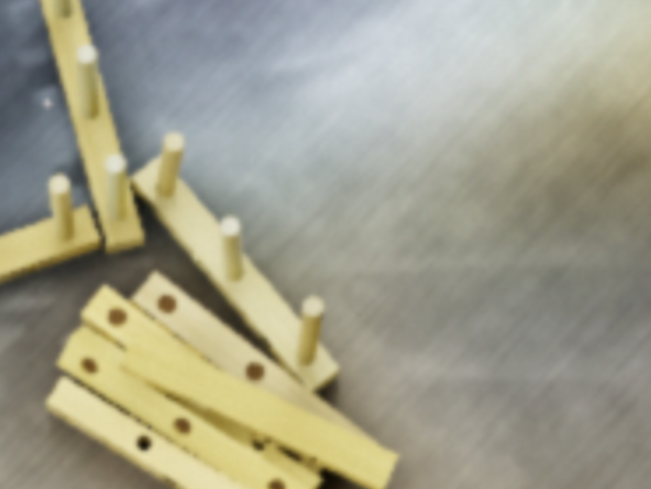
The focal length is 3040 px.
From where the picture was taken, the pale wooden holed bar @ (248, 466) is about 5 feet away.
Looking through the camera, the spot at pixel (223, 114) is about 5 feet away.
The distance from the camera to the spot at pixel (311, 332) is 5 feet.
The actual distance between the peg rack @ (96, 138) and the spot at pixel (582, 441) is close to 1 foot.
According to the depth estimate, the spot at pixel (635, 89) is 5 feet from the camera.
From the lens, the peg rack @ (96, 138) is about 5 feet away.
